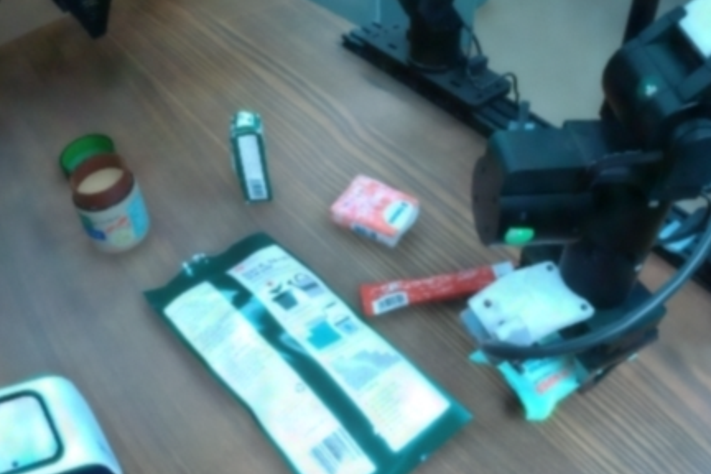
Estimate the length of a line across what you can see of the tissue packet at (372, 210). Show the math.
Physical size: about 7.4 cm
Edge pixels: (341, 195), (408, 227)
Apparent size = sqrt((408 - 341)^2 + (227 - 195)^2) = 74 px
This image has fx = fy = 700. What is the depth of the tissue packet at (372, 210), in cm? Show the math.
Depth = focal length * physical size / apparent size = 700 * 7.4 / 74 = 70.0 cm
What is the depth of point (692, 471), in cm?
51.9
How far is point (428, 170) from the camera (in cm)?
74.6
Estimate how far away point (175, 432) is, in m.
0.523
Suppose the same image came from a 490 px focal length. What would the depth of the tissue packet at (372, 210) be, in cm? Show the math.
Depth = focal length * physical size / apparent size = 490 * 7.4 / 74 = 49.0 cm
